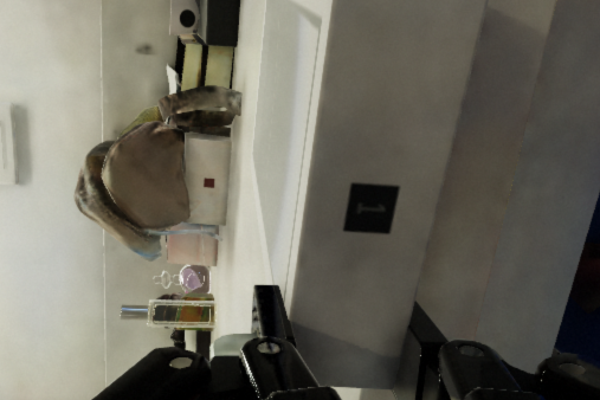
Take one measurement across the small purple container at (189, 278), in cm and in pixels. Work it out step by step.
Actual size ~ 8.5 cm
Edges: (152, 278), (211, 278)
Apparent size = 211 - 152 = 59 px
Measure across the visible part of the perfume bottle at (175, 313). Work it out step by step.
Actual size ~ 8.5 cm
Edges: (148, 313), (217, 314)
Apparent size = sqrt((217 - 148)**2 + (314 - 313)**2) = 69 px
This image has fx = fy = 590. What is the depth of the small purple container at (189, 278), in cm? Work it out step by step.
Depth = focal length * actual size / apparent size = 590 * 8.5 / 59 = 85.0 cm
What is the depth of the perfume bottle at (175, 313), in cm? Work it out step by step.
Depth = focal length * actual size / apparent size = 590 * 8.5 / 69 = 72.7 cm
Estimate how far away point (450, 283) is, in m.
0.200
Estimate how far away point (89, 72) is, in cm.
78.3
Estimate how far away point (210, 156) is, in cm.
63.1
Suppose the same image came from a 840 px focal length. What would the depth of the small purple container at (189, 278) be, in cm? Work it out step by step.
Depth = focal length * actual size / apparent size = 840 * 8.5 / 59 = 121.0 cm
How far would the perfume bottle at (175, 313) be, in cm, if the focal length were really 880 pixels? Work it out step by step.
Depth = focal length * actual size / apparent size = 880 * 8.5 / 69 = 108.4 cm
